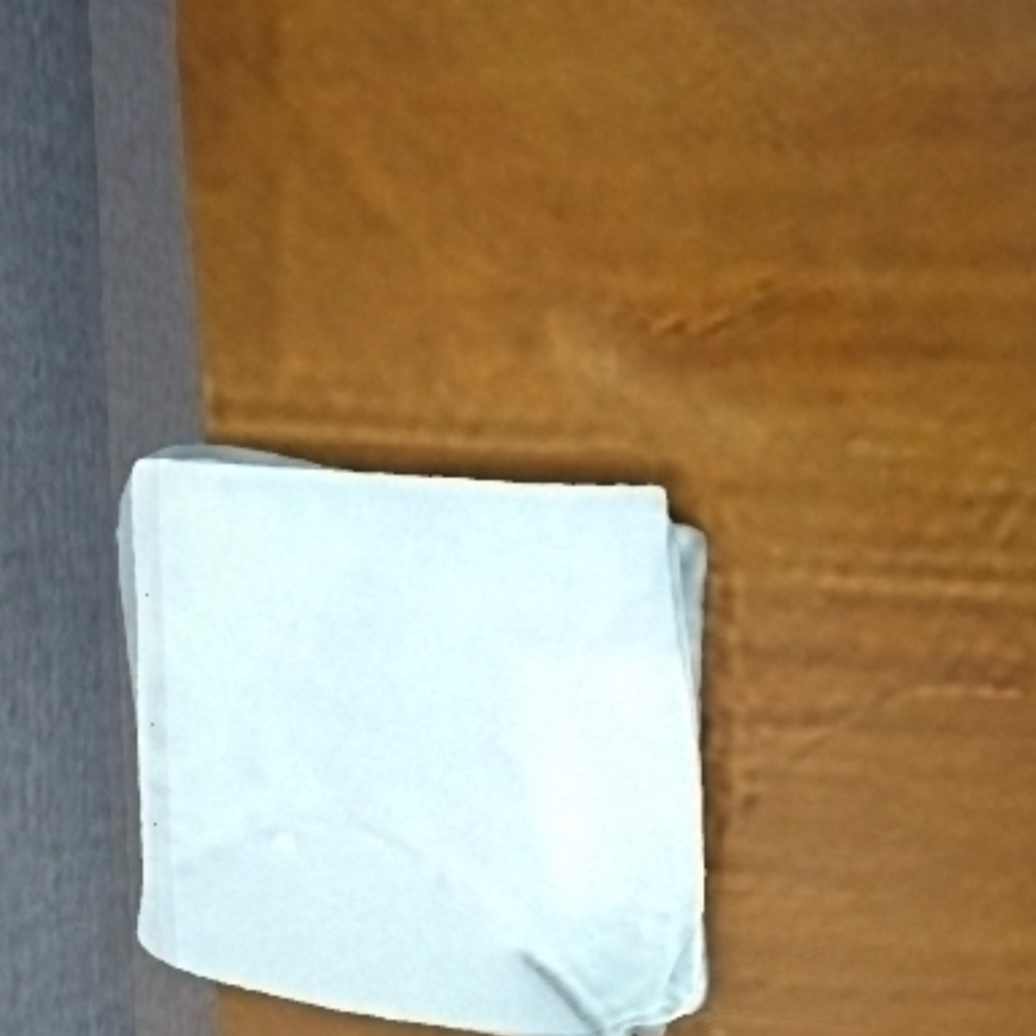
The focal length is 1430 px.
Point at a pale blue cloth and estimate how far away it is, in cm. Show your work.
Location: (349, 756)
Endpoints: (432, 478), (436, 1025)
Span in the image = sqrt((436 - 432)^2 + (1025 - 478)^2) = 547 px
True span ≈ 10.7 cm
Depth = focal length * true span / span in the image = 1430 * 10.7 / 547 = 28.0 cm
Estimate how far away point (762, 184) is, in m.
0.251
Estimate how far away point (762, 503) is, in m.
0.259
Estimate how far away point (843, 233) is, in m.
0.250
